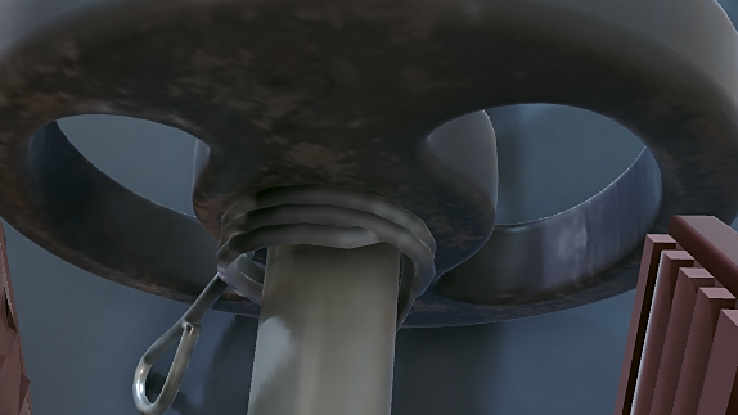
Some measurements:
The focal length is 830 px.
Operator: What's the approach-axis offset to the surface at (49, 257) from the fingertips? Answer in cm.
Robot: 15.9 cm along the approach axis.
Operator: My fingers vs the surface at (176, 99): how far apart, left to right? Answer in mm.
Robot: I'd say 23 mm left.
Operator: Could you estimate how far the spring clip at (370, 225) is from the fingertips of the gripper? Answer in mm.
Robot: 70 mm.
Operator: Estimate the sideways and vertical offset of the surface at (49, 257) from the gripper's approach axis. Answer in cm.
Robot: The sideways and vertical offset from the gripper's axis to the surface at (49, 257) is 8.5 cm left and 5.6 cm down.
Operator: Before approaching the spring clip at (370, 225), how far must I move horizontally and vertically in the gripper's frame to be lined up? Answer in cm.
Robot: It's 0.7 cm right and 1.4 cm down in the gripper's frame.
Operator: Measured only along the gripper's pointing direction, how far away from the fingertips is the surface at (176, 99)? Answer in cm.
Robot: About 5.4 cm.
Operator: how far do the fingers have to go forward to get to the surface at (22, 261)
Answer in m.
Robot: It's 0.158 m.
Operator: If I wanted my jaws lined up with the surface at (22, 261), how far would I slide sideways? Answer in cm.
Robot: From here, 9.3 cm left.
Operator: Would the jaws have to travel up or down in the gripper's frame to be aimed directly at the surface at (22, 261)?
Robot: In the gripper's frame, the vertical direction toward the surface at (22, 261) is down.
